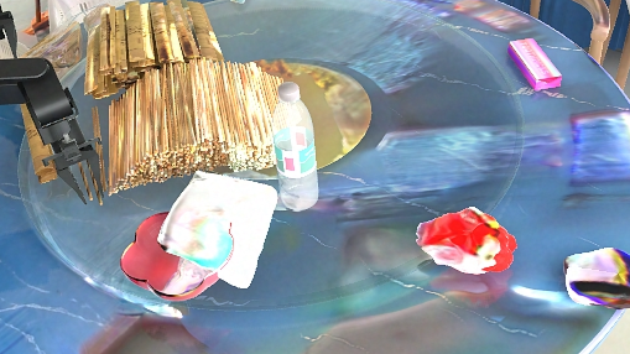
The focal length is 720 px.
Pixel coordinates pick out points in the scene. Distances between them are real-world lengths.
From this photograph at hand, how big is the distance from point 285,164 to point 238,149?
163 millimetres

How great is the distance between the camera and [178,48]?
1561 mm

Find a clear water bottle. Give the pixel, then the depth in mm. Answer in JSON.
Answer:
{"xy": [298, 175], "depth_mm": 1168}

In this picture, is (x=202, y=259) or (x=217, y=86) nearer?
(x=202, y=259)

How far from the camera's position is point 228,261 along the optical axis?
43.20 inches

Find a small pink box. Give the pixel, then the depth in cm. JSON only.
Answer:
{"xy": [537, 68], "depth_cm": 149.9}

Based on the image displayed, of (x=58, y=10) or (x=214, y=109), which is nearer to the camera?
(x=214, y=109)

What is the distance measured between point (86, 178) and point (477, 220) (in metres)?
0.707

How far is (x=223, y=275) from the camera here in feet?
3.550

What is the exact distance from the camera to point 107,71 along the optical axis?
1.507 m

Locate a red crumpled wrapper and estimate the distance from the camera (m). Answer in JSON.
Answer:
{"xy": [464, 229], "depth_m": 1.135}

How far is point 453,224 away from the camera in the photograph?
1142 millimetres

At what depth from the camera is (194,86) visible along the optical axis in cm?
140.2

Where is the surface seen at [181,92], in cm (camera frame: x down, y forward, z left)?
(-16.5, 139.7, 26.1)

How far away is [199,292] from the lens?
1.074m

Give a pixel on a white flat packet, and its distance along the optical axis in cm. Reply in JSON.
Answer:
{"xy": [207, 220], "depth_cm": 113.9}

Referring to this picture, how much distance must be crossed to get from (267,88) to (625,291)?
0.760 m

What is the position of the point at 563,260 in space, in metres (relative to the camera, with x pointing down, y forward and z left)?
(0.130, 1.116, -0.387)

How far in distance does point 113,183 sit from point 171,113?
0.570 feet

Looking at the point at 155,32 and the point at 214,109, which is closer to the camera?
the point at 214,109

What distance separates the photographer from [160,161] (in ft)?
4.222
